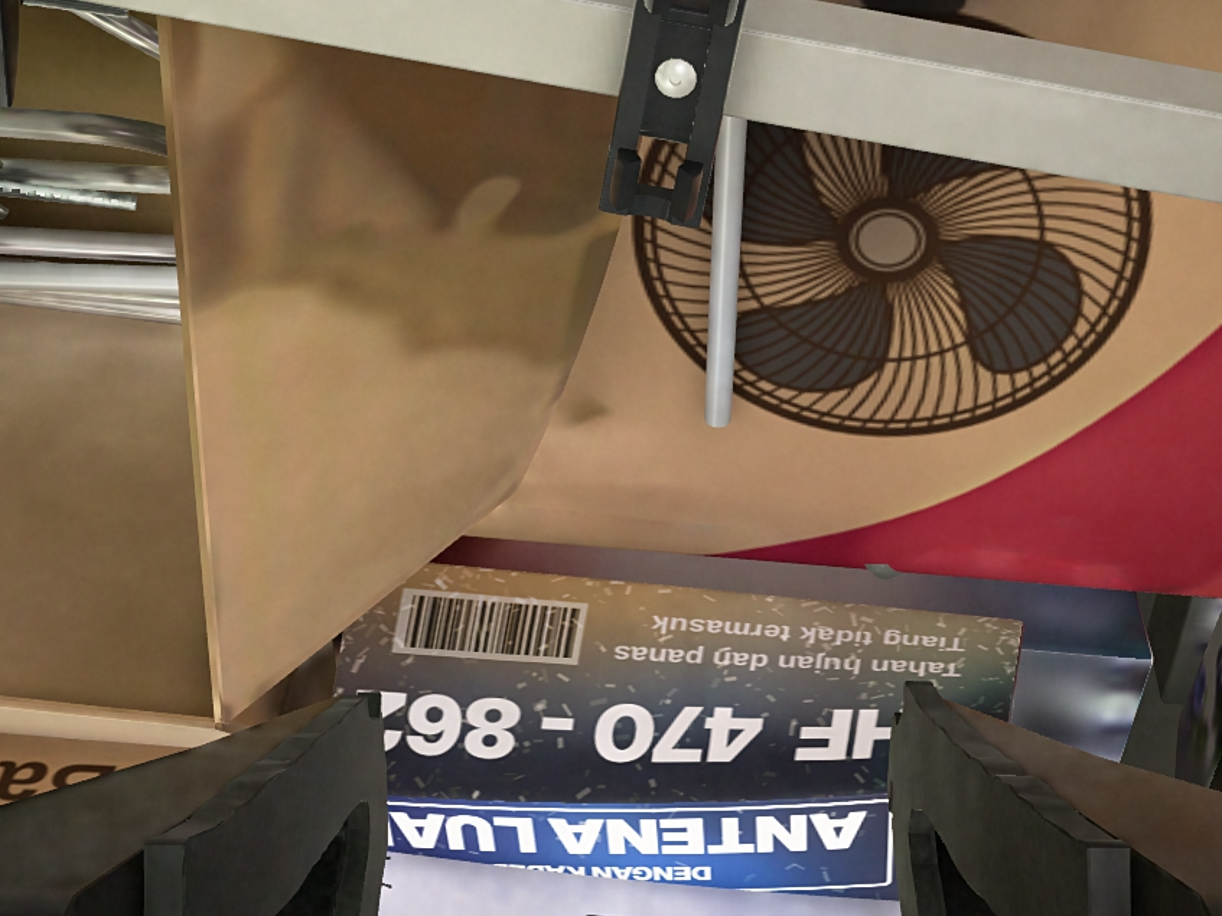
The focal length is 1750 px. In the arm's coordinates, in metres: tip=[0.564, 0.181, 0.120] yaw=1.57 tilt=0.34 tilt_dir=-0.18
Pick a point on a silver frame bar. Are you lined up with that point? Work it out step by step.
Silver frame bar: pixel (1108, 103)
Where the gripper would land: (686, 186)
Gap right in the image ≈ 0.060 m
Gap up in the image ≈ 0.008 m
Image right, in the arm's axes = (cos(yaw), sin(yaw)) = (cos(1.57), sin(1.57)) = (0.001, 1.000)
Image up, in the arm's axes = (-sin(yaw), cos(yaw)) = (-1.000, 0.001)
Move = gap right * image right + gap up * image up = 0.060 * (0.001, 1.000) + 0.008 * (-1.000, 0.001) = (-0.008, 0.060) m
Goal = tip + move = (0.564, 0.181) + (-0.008, 0.060) = (0.556, 0.241) m
Length of the move = sqrt((-0.008)^2 + 0.060^2) = 0.061 m
Lined up (within 0.02 m)? 0.061 >= 0.02, so no
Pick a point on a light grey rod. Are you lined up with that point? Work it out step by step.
Light grey rod: pixel (732, 163)
Where the gripper would land: (686, 186)
Gap right in the image ≈ 0.006 m
Gap up in the image ≈ -0.094 m
Image right, in the arm's axes = (cos(yaw), sin(yaw)) = (cos(1.57), sin(1.57)) = (0.001, 1.000)
Image up, in the arm's axes = (-sin(yaw), cos(yaw)) = (-1.000, 0.001)
Move = gap right * image right + gap up * image up = 0.006 * (0.001, 1.000) + (-0.094) * (-1.000, 0.001) = (0.094, 0.006) m
Goal = tip + move = (0.564, 0.181) + (0.094, 0.006) = (0.658, 0.187) m
Length of the move = sqrt(0.094^2 + 0.006^2) = 0.094 m
Lined up (within 0.02 m)? 0.094 >= 0.02, so no
